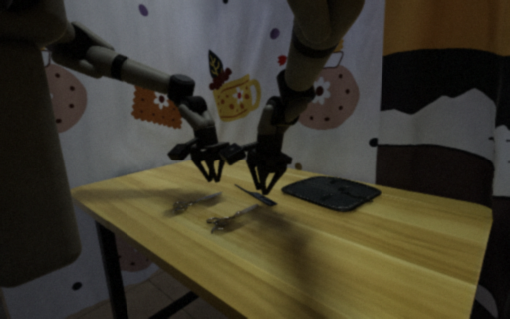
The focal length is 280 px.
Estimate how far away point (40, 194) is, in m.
0.332
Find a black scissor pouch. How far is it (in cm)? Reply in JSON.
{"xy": [328, 197], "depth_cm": 72.4}
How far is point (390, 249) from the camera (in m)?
0.501
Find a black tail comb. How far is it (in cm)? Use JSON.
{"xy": [262, 198], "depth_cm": 74.6}
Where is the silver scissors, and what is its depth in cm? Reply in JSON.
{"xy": [241, 213], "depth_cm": 65.4}
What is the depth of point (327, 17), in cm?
29.1
